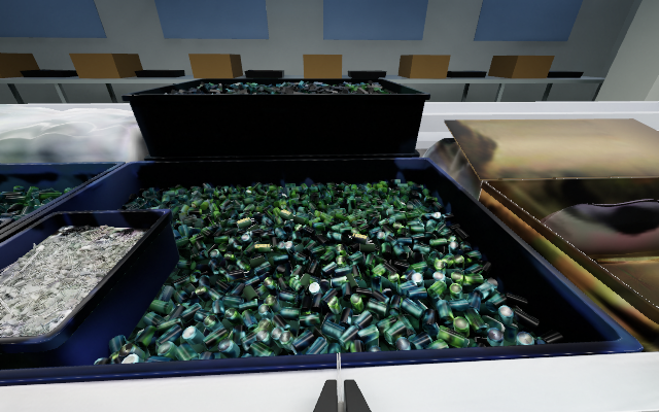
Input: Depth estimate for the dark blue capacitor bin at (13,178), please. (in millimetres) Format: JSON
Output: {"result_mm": 338}
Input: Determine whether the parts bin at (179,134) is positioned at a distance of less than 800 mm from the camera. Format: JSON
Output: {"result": true}
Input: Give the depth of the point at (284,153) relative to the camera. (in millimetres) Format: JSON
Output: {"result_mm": 361}
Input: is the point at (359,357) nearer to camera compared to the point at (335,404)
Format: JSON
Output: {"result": false}
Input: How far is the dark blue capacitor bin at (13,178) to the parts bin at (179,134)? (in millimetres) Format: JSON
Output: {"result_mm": 221}
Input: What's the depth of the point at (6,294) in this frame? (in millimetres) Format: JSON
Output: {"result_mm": 165}
